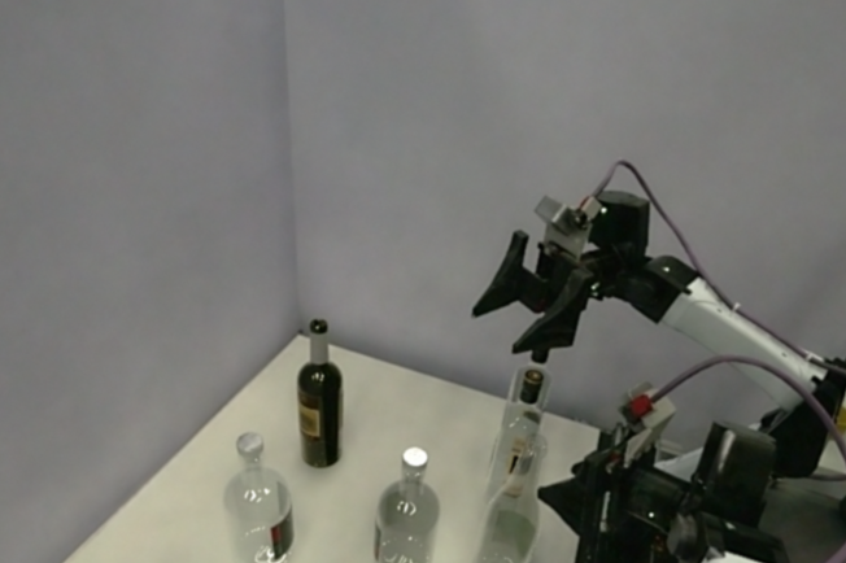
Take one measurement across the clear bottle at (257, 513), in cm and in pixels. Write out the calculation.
Actual size ≈ 8.9 cm
Endpoints: (224, 517), (291, 510)
Size in pixels = sqrt((291 - 224)^2 + (517 - 510)^2) = 67 px
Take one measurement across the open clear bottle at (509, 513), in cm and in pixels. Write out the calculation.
Actual size ≈ 7.4 cm
Endpoints: (488, 507), (540, 522)
Size in pixels = sqrt((540 - 488)^2 + (522 - 507)^2) = 54 px
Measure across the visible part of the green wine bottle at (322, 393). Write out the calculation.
Actual size ≈ 7.4 cm
Endpoints: (297, 393), (343, 393)
Size in pixels = 343 - 297 = 46 px
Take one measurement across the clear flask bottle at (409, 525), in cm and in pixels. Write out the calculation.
Actual size ≈ 8.9 cm
Endpoints: (375, 522), (438, 529)
Size in pixels = sqrt((438 - 375)^2 + (529 - 522)^2) = 63 px
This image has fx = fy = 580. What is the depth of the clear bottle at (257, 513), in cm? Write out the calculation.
Depth = focal length * actual size / size in pixels = 580 * 8.9 / 67 = 77.0 cm
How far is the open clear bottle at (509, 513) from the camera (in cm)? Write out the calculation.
Depth = focal length * actual size / size in pixels = 580 * 7.4 / 54 = 79.5 cm
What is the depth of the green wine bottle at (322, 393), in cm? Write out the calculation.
Depth = focal length * actual size / size in pixels = 580 * 7.4 / 46 = 93.3 cm
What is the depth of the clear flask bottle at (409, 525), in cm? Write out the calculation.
Depth = focal length * actual size / size in pixels = 580 * 8.9 / 63 = 81.9 cm
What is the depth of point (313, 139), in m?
1.08
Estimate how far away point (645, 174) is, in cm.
93.0
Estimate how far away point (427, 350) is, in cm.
128.4
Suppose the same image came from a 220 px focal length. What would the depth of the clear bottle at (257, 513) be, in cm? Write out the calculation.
Depth = focal length * actual size / size in pixels = 220 * 8.9 / 67 = 29.2 cm
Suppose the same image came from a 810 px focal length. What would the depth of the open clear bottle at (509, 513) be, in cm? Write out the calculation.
Depth = focal length * actual size / size in pixels = 810 * 7.4 / 54 = 111.0 cm
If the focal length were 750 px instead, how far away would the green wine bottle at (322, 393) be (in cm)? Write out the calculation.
Depth = focal length * actual size / size in pixels = 750 * 7.4 / 46 = 120.7 cm
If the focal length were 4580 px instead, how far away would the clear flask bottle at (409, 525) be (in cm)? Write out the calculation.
Depth = focal length * actual size / size in pixels = 4580 * 8.9 / 63 = 647.0 cm
